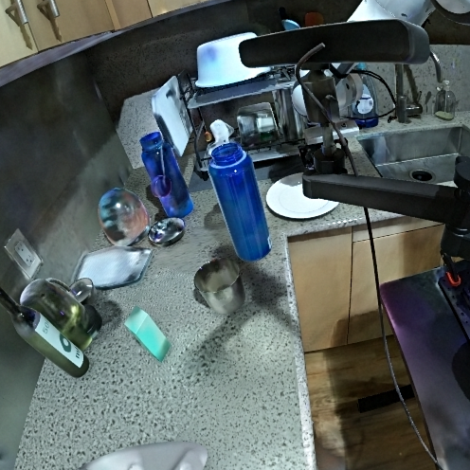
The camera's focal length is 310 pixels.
Would a 1.6 in slot accommodate the blue water bottle near 249,222 widthwise? Yes or no?
No.
Work out whether the blue water bottle near 249,222 or the black dish rack near 250,90 is the more distant one.
black dish rack
